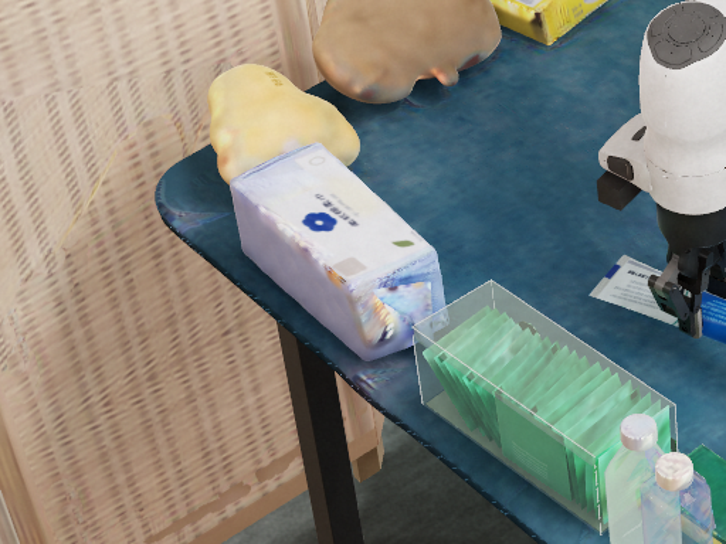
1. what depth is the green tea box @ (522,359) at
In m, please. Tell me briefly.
Roughly 2.47 metres.
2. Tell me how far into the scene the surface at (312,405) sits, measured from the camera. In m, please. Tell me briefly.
Close to 2.99 metres.
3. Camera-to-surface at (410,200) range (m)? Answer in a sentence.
It's about 2.79 metres away.
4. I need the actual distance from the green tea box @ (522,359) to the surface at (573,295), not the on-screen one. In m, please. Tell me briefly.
Roughly 0.21 metres.
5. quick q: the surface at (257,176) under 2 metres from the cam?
no
